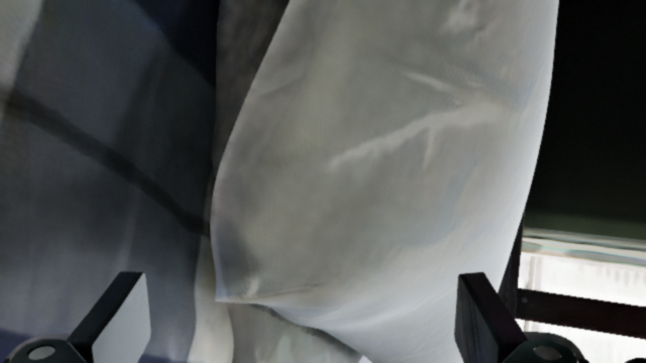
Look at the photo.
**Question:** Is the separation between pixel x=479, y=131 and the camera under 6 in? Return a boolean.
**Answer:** false

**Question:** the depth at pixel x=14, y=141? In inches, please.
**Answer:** ~8.3 in

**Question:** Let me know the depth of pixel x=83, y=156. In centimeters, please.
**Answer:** ~24.2 cm

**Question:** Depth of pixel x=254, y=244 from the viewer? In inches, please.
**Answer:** ~8.2 in

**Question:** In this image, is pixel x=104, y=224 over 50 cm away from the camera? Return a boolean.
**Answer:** false

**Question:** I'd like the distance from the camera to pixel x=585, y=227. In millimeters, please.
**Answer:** ~1536 mm

